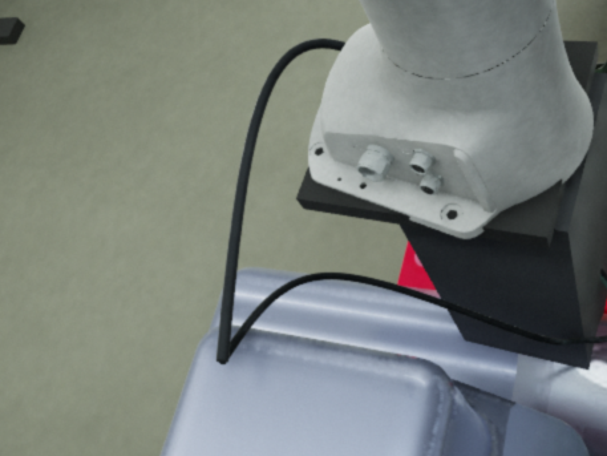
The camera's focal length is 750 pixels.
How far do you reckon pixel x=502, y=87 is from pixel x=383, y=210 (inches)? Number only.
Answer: 6.2
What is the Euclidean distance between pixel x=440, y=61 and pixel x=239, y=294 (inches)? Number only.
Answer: 25.1
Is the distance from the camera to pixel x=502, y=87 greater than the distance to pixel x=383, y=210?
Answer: nope
